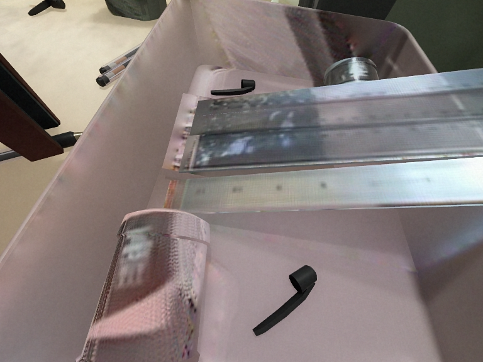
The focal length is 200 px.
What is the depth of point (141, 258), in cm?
9.0
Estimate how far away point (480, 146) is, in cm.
11.5
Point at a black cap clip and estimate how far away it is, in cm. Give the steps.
Position in the image: (44, 3)
Edge pixels: (29, 15), (49, 2)
Span in the image = sqrt((49 - 29)^2 + (15 - 2)^2) = 24 px
True span ≈ 3.2 cm
Depth = focal length * true span / span in the image = 200 * 3.2 / 24 = 26.7 cm
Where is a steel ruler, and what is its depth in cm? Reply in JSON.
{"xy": [371, 182], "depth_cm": 11.8}
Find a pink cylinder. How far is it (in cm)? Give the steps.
Position in the image: (171, 247)
Edge pixels: (103, 283), (202, 292)
Span in the image = sqrt((202 - 103)^2 + (292 - 283)^2) = 99 px
True span ≈ 4.5 cm
Depth = focal length * true span / span in the image = 200 * 4.5 / 99 = 9.1 cm
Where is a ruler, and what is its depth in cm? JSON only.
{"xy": [440, 82], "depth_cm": 14.5}
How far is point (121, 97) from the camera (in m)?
0.116
